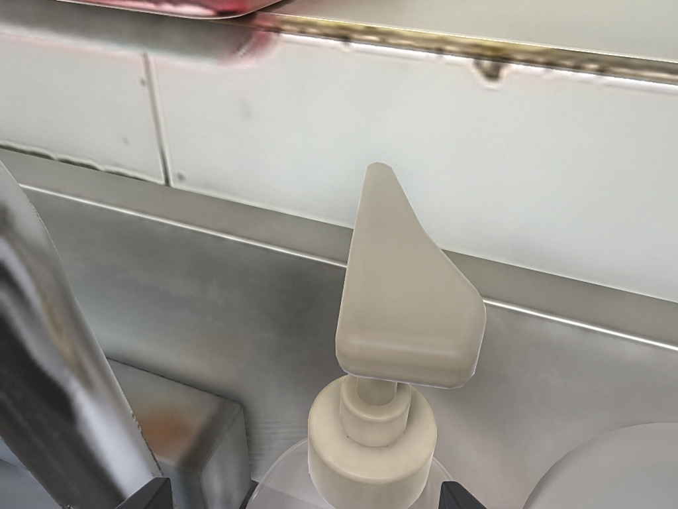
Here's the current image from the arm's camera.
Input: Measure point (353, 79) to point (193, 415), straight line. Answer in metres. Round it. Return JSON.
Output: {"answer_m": 0.17}
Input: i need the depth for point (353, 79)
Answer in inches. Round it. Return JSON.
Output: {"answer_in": 7}
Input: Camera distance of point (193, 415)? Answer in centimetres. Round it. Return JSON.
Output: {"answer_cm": 24}
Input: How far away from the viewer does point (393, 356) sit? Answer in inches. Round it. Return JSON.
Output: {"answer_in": 3}
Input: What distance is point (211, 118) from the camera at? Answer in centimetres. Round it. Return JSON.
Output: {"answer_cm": 20}
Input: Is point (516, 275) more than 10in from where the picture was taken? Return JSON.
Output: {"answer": false}
